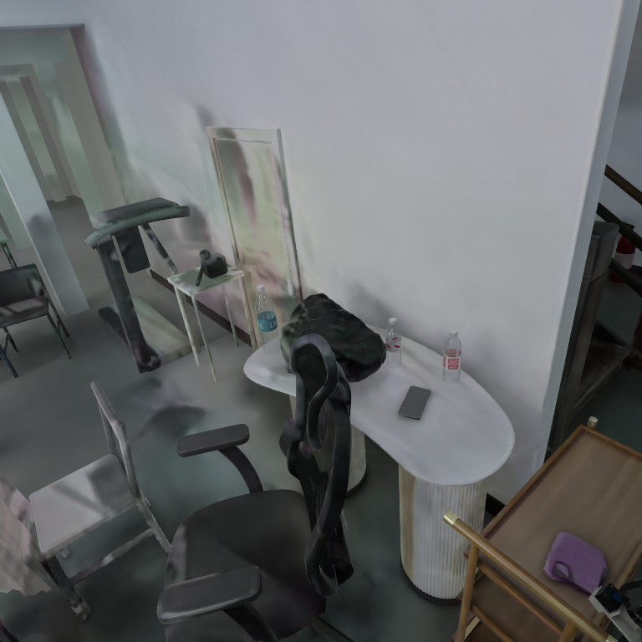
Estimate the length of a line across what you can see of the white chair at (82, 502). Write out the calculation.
True size ≈ 43.1 cm
Opposite edges: (33, 521), (137, 482)
Size in pixels = √((137 − 33)² + (521 − 482)²) = 111 px
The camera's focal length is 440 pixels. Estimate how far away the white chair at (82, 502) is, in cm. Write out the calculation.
Depth = focal length × true size ÷ size in pixels = 440 × 43.1 ÷ 111 = 170.8 cm
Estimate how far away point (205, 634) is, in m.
1.26
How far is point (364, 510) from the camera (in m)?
2.06
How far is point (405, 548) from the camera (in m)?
1.67
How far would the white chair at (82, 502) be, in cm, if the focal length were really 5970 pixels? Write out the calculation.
Depth = focal length × true size ÷ size in pixels = 5970 × 43.1 ÷ 111 = 2318.1 cm
